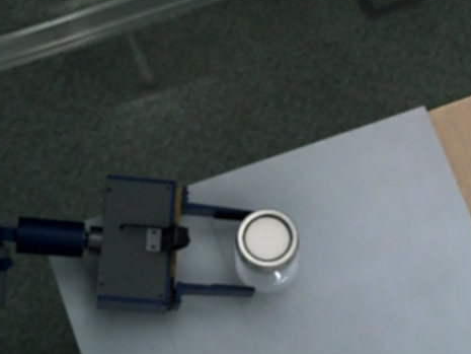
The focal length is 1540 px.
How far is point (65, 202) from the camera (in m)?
2.53
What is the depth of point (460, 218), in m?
1.90
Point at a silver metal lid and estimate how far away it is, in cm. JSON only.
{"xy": [266, 246], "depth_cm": 177.7}
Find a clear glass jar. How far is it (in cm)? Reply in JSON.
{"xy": [263, 284], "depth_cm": 182.7}
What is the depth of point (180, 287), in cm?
180.0
